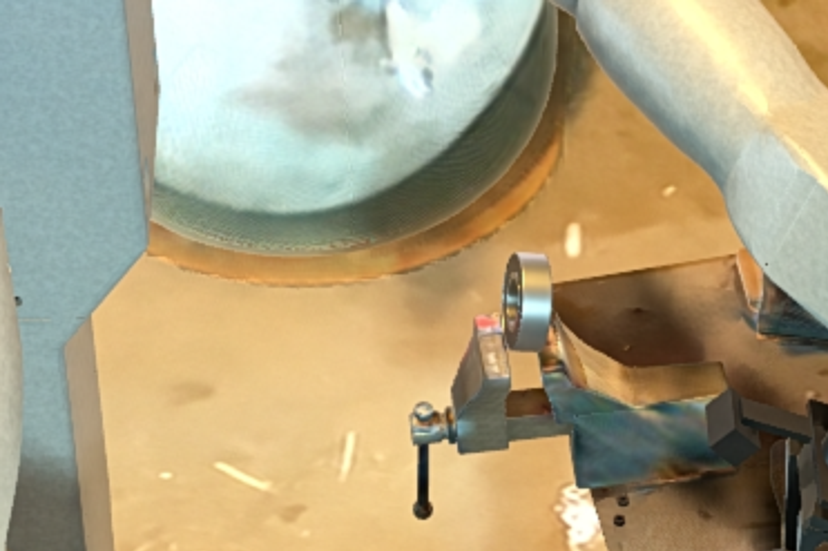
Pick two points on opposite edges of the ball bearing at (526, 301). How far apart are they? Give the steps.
Real size ≈ 6.5 cm
Endpoints: (526, 252), (526, 351)
Apparent size = 351 − 252 = 99 px
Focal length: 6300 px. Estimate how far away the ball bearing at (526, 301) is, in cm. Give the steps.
Depth = focal length × real size / apparent size = 6300 × 6.5 / 99 = 413.6 cm
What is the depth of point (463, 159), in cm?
586.4
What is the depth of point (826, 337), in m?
4.30
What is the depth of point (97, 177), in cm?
392.2
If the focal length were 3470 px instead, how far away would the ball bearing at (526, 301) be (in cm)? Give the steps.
Depth = focal length × real size / apparent size = 3470 × 6.5 / 99 = 227.8 cm
